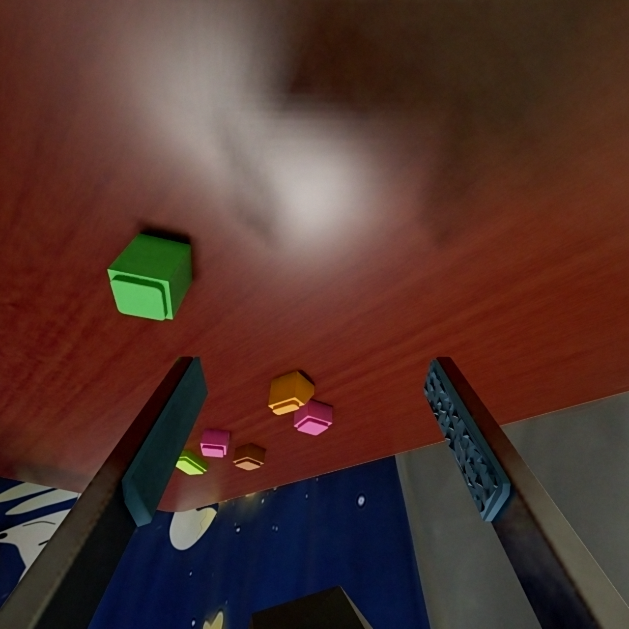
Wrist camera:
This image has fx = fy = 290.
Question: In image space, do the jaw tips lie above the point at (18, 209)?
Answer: No.

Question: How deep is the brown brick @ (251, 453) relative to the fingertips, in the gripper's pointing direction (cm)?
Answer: 17 cm.

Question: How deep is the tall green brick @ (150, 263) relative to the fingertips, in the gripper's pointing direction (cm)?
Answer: 7 cm.

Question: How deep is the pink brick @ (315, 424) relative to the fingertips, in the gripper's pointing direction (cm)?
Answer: 12 cm.

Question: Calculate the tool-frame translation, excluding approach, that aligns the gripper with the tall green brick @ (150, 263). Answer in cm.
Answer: Left by 9 cm, up by 3 cm.

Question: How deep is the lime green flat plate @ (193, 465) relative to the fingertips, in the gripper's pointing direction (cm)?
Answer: 18 cm.

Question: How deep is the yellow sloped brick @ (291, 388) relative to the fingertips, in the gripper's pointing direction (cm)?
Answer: 11 cm.

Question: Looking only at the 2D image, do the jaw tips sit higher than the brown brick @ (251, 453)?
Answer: Yes.

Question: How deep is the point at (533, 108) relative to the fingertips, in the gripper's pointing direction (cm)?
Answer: 7 cm.

